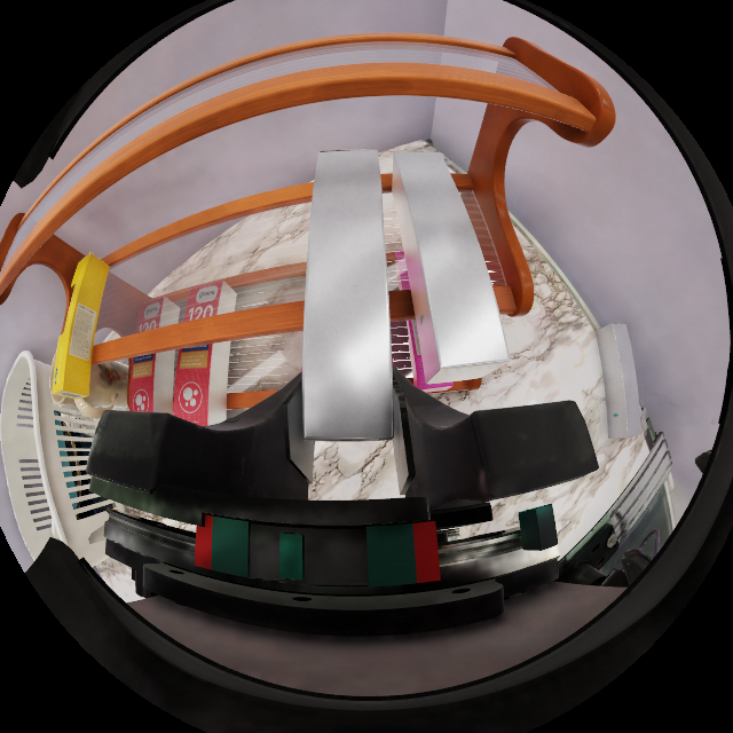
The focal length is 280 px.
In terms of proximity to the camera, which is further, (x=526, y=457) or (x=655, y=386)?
(x=655, y=386)

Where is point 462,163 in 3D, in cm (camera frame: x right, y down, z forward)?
(19.2, -40.8, 42.4)

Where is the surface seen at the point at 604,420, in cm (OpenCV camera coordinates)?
(36.1, 8.3, 30.3)

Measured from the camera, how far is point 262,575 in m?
0.025

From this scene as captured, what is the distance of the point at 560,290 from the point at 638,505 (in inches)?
16.13

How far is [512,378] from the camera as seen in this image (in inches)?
12.80

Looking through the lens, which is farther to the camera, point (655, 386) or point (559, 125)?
point (655, 386)

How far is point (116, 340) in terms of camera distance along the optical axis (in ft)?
0.625

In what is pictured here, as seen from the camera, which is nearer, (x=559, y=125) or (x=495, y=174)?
(x=559, y=125)

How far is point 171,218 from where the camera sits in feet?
0.993

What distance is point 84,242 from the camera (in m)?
0.212

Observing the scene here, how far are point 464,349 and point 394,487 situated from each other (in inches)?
9.31

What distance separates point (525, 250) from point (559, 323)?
12.9 cm

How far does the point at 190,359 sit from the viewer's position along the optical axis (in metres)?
0.283

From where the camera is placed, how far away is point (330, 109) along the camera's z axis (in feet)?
0.944

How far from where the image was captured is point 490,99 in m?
0.060

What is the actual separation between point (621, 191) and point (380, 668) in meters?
0.452
